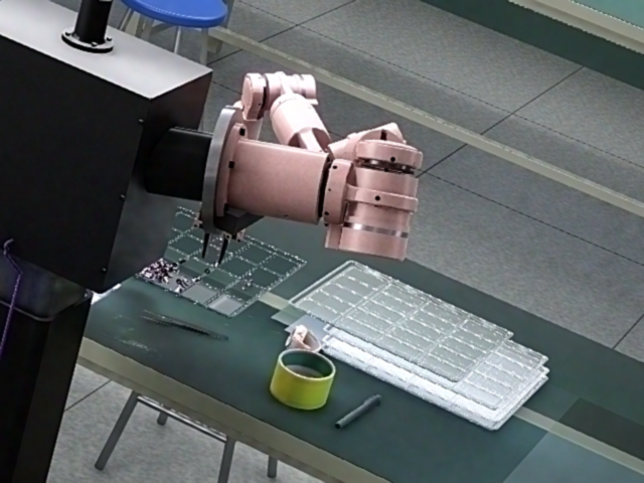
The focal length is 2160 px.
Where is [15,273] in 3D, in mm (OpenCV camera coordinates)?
(-406, 42, 2858)

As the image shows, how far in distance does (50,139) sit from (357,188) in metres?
0.40

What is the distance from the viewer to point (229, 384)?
10.341ft

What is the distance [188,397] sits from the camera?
122.96 inches

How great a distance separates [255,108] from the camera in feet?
10.59

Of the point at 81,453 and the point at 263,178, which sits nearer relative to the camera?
the point at 263,178

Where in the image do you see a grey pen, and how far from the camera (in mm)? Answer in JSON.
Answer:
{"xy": [364, 406], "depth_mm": 3187}

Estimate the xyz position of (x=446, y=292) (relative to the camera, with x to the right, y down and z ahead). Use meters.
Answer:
(0.211, 0.086, 3.667)

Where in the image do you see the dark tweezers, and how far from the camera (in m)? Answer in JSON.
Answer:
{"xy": [193, 329], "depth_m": 3.275}

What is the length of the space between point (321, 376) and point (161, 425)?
140.6 centimetres

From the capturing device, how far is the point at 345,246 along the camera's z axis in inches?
107.47

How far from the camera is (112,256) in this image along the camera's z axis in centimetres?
276.1

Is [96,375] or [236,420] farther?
[96,375]

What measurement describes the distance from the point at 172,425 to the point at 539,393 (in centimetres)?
134.8

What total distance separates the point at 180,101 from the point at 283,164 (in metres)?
0.16

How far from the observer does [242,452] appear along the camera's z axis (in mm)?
4549

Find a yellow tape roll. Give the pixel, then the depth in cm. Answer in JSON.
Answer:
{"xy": [309, 371], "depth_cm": 321.5}

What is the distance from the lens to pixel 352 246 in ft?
8.93

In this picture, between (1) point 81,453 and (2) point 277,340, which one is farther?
(1) point 81,453

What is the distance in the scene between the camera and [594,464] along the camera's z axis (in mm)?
3239
